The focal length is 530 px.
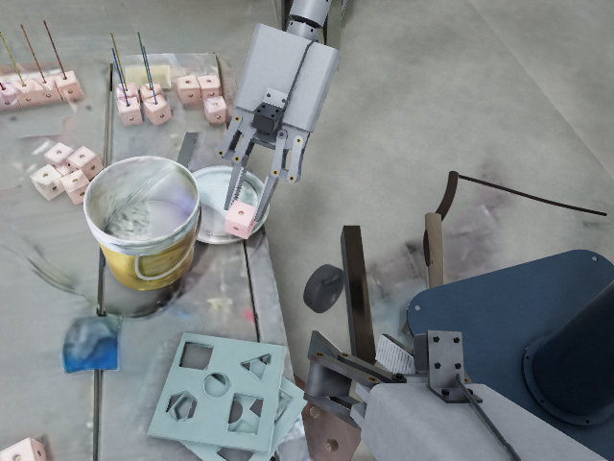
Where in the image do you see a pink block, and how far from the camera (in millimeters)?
(244,218), 621 millimeters

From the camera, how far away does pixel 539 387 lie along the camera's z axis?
103.4cm

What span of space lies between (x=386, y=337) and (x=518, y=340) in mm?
765

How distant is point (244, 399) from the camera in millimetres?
584

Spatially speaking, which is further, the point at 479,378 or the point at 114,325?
the point at 479,378

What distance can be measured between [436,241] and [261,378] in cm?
103.0

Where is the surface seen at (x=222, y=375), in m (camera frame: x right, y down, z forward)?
(-0.096, 0.163, 0.598)

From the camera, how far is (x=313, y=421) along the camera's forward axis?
0.879m

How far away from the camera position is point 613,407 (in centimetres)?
102.7

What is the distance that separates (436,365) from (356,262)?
96.3 centimetres

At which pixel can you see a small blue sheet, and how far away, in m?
(90,348), 0.610 m

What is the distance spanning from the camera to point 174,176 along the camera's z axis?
0.640 meters

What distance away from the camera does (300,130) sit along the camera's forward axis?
1.982 ft

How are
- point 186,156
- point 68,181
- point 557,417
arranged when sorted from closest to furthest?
point 68,181 → point 186,156 → point 557,417

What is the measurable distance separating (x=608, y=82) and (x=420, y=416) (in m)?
2.164

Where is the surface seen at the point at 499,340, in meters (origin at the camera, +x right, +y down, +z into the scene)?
(0.400, 0.229, 1.104)

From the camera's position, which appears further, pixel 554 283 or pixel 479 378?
pixel 554 283

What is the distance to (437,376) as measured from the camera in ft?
1.080

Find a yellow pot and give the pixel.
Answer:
[122, 190]

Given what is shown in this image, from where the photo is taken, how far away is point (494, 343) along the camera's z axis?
1.100 metres

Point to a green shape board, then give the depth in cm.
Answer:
(206,418), 56.3 cm
